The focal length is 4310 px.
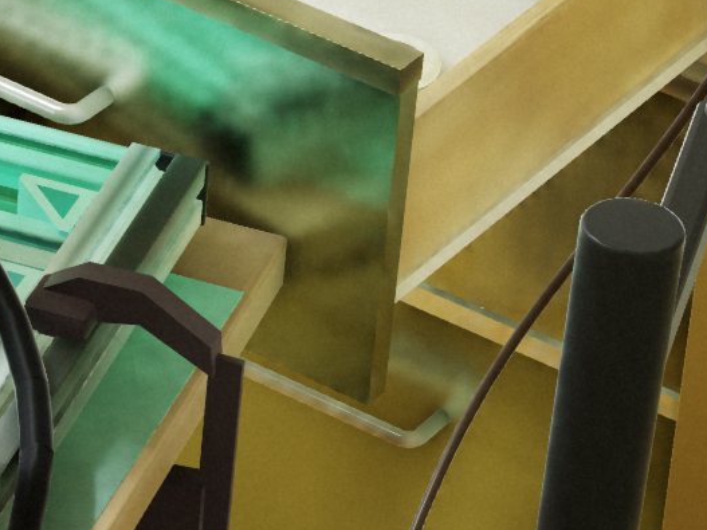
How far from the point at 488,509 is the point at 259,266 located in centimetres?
59.2

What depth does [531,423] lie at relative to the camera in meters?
2.563

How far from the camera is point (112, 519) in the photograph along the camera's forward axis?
74.04 inches

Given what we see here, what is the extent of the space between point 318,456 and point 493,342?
0.178 m

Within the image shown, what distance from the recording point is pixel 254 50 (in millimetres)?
2038

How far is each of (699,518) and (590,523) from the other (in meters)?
1.054

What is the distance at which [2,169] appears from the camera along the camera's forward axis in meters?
2.053

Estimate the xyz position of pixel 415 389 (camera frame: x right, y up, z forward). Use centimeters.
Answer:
(3.7, -7.5, 260.5)

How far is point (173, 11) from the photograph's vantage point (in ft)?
6.746

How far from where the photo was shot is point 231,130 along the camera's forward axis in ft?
6.790

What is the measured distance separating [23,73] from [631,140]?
435 millimetres

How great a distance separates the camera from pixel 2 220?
200.8 cm

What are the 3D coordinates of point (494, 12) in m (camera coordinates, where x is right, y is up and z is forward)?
(0.076, 0.137, 2.336)

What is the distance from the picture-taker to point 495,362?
181.9 centimetres

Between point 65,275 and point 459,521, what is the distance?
0.746 m

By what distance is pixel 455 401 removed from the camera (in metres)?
2.590

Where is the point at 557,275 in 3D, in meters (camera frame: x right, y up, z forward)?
(0.086, -0.005, 1.806)
